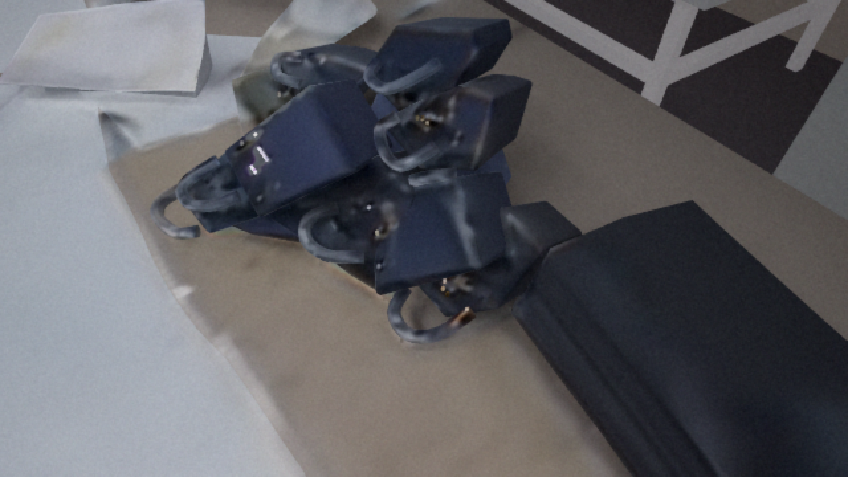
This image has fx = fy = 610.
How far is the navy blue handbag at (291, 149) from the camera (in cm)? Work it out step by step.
True span ≈ 24.5 cm
Endpoints: (238, 179), (370, 108)
Span in the image = sqrt((370 - 238)^2 + (179 - 108)^2) = 150 px
Depth = focal length * true span / span in the image = 610 * 24.5 / 150 = 99.6 cm
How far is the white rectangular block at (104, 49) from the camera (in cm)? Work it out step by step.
True span ≈ 39.0 cm
Endpoints: (18, 49), (209, 49)
Span in the image = 209 - 18 = 191 px
Depth = focal length * true span / span in the image = 610 * 39.0 / 191 = 124.6 cm
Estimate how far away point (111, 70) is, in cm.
122.9
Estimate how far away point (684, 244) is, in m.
0.898
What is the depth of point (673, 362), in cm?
76.5
